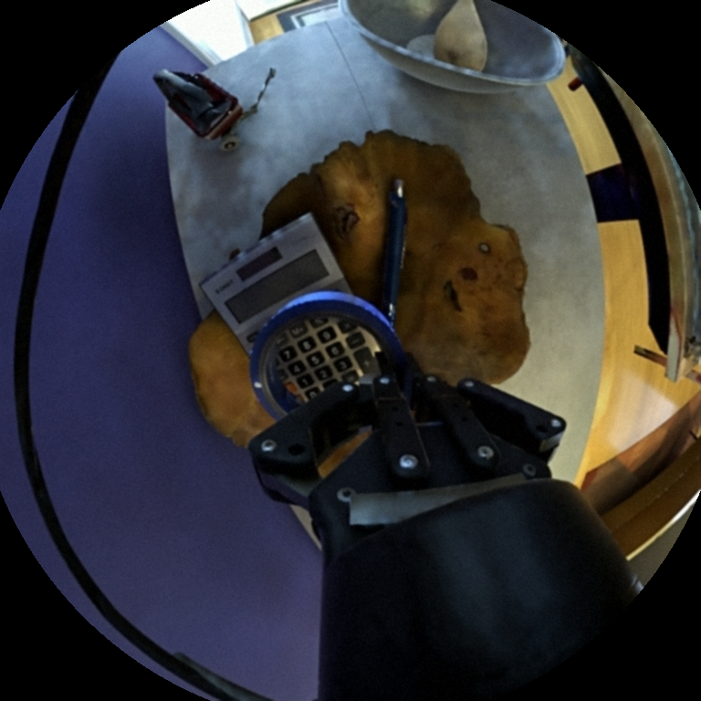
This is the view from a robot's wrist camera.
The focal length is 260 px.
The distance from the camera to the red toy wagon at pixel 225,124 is 15.2cm.
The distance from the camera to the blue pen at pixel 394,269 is 18.2cm.
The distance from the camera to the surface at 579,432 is 24.1cm.
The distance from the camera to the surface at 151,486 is 15.2cm.
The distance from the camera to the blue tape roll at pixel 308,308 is 13.6cm.
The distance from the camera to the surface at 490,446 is 7.1cm.
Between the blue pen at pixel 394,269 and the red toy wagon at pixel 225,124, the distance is 20.7cm.
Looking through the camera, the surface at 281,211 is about 16.6cm away.
